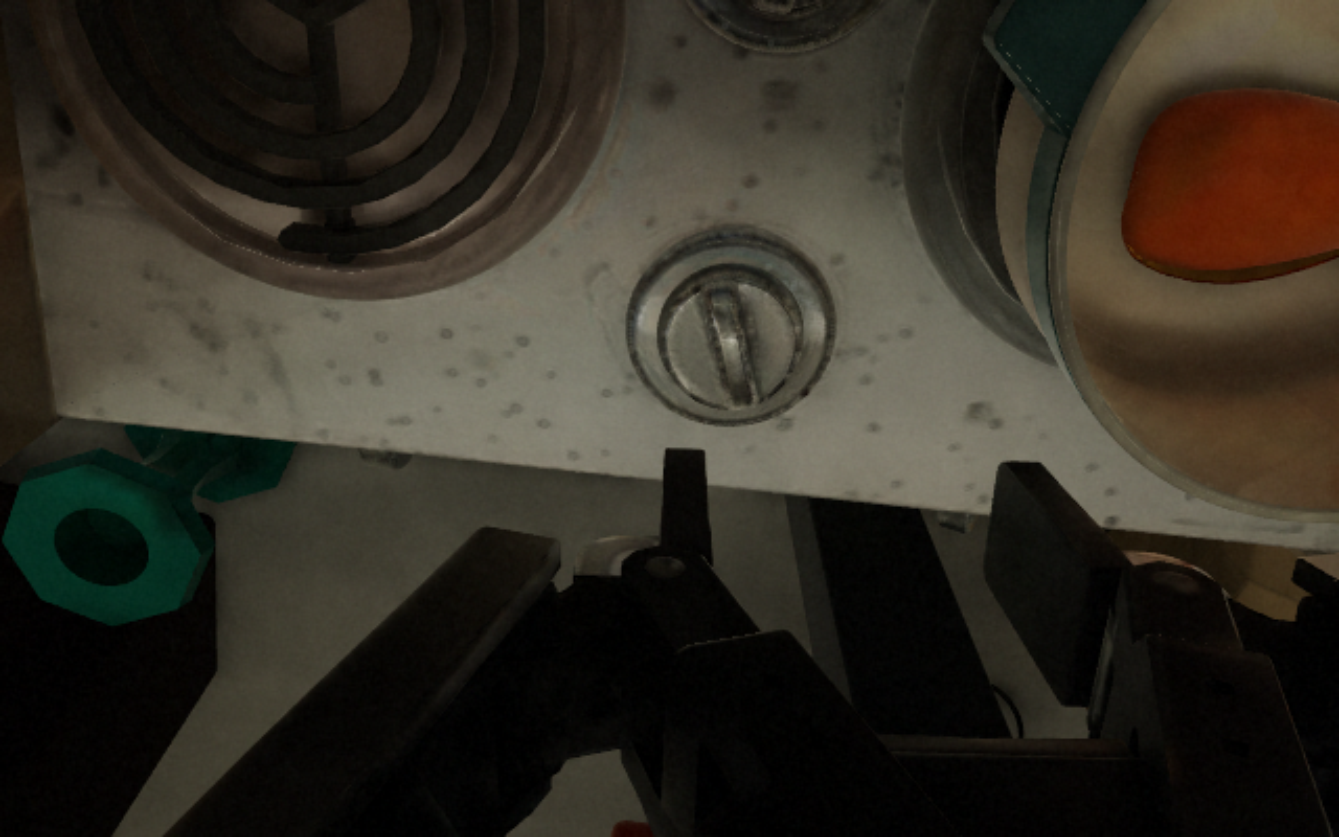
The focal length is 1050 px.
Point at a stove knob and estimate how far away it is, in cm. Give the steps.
Position in the image: (750, 342)
Endpoints: (656, 336), (802, 336)
Span in pixels = 802 - 656 = 146 px
Real span ≈ 3.6 cm
Distance from the camera = focal length * real span / span in pixels = 1050 * 3.6 / 146 = 25.9 cm
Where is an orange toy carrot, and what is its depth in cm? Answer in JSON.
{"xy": [1243, 199], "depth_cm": 21.6}
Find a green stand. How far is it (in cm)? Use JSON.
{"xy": [84, 519], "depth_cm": 77.4}
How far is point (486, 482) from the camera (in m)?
0.938
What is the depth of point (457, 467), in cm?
93.2
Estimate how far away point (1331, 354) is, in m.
0.249
